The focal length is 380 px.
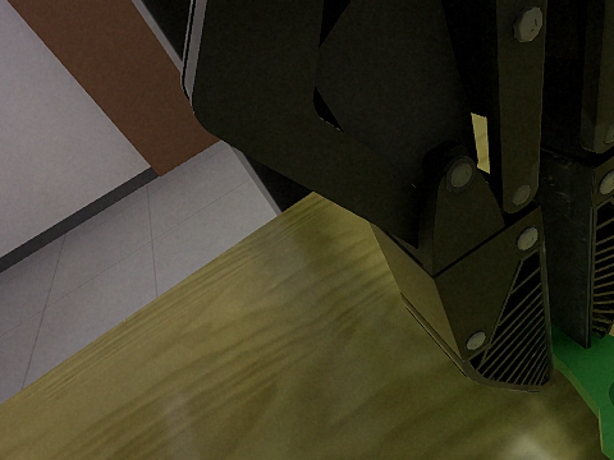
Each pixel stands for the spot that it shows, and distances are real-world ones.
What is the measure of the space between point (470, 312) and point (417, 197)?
0.092ft

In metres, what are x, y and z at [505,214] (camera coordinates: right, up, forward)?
(0.036, 0.003, 0.066)

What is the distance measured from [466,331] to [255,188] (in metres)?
1.92

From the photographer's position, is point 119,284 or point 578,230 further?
point 119,284

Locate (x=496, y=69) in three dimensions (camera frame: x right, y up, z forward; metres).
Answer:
(0.024, 0.020, 0.046)

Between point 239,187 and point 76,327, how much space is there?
37.78 inches

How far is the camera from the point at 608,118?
59 millimetres

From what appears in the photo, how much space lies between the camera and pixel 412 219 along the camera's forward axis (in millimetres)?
61

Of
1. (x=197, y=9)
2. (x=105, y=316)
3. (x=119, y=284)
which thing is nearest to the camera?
(x=197, y=9)

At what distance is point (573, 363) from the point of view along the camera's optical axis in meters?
0.10

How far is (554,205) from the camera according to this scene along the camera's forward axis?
77 mm

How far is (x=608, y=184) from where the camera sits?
0.07 meters

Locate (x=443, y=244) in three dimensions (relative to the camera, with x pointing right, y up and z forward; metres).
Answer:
(0.022, -0.002, 0.060)

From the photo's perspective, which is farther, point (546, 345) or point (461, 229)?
point (546, 345)

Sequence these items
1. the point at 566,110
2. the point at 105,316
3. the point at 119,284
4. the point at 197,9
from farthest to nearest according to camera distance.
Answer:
the point at 119,284 > the point at 105,316 > the point at 566,110 > the point at 197,9

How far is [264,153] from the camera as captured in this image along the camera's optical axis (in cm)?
4.8

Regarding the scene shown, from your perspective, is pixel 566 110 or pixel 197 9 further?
pixel 566 110

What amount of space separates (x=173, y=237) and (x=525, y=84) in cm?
203.8

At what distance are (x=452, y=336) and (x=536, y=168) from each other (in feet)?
0.12

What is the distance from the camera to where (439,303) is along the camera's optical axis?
6.8 cm

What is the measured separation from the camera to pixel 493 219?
0.06 m

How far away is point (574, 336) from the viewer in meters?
0.10

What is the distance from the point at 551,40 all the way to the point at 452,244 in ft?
0.12
